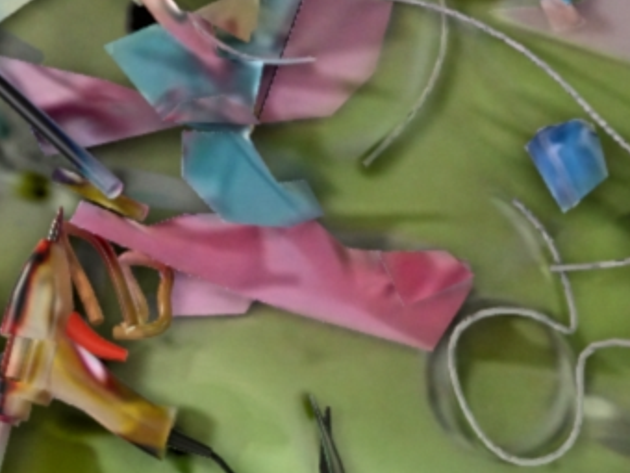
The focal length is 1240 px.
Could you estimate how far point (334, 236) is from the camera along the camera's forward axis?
765 mm

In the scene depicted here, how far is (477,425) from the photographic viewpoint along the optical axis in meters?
0.72

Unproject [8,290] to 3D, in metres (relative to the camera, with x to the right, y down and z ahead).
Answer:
(-0.194, 0.034, 0.773)

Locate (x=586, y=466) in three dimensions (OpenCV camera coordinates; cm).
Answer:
(15.4, 13.1, 72.2)

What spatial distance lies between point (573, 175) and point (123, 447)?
0.31 m

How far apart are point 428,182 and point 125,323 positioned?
0.20 m

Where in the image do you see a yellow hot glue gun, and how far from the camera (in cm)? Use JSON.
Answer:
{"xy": [49, 340], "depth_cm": 72.7}

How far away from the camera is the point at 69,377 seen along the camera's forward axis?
725 mm

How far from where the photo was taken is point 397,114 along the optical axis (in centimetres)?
78.1

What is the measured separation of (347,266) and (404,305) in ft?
0.16

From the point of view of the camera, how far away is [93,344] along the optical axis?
0.74 m

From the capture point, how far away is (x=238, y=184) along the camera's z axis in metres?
0.74

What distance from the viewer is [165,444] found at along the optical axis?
2.377 ft

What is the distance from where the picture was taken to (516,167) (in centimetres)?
76.7
